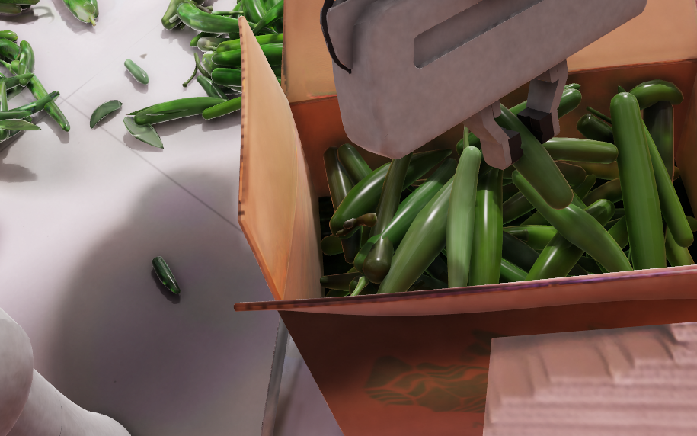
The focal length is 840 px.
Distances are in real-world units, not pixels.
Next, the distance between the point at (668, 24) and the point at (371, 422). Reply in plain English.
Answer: The Euclidean distance from the point at (668, 24) to the point at (371, 422) measures 0.347 m.
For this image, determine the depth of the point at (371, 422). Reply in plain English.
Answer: The distance between the lens and the point at (371, 422) is 0.611 m.
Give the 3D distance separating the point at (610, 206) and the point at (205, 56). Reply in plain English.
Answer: The distance from the point at (610, 206) to the point at (205, 56) is 0.604 m.
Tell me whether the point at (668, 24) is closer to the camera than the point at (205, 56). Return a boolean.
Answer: true
